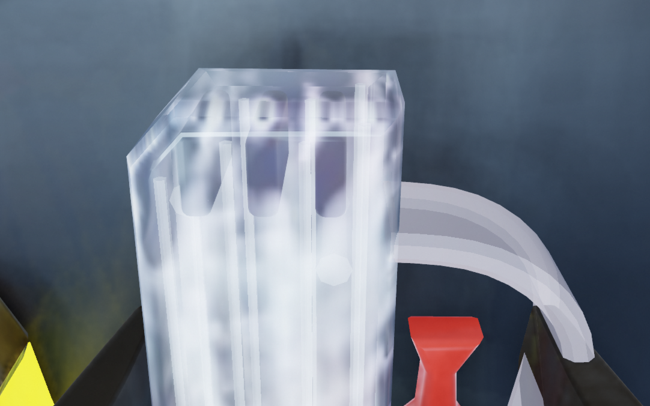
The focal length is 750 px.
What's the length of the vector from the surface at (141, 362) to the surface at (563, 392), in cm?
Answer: They're about 5.0 cm apart.
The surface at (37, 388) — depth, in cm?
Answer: 13.6 cm, roughly.
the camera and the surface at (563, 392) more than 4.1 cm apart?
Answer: Yes.
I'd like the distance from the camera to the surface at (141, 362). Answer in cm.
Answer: Depth: 9.0 cm.
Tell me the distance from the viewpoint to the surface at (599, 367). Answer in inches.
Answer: Maybe 3.3 in.
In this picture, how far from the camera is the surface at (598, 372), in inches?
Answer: About 3.3 in.
